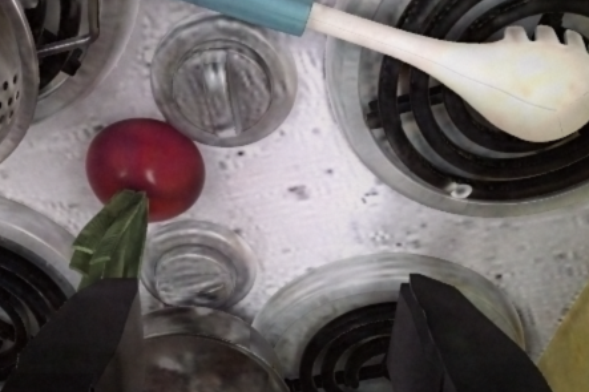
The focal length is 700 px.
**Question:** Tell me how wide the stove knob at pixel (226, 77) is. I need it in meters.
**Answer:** Looks like 0.036 m.

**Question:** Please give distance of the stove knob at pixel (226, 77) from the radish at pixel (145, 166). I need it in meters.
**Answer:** Somewhere around 0.050 m.

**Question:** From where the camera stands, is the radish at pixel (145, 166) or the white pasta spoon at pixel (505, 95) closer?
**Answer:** The white pasta spoon, by the look of it.

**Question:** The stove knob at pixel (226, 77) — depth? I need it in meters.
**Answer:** The stove knob at pixel (226, 77) sits about 0.240 m away.

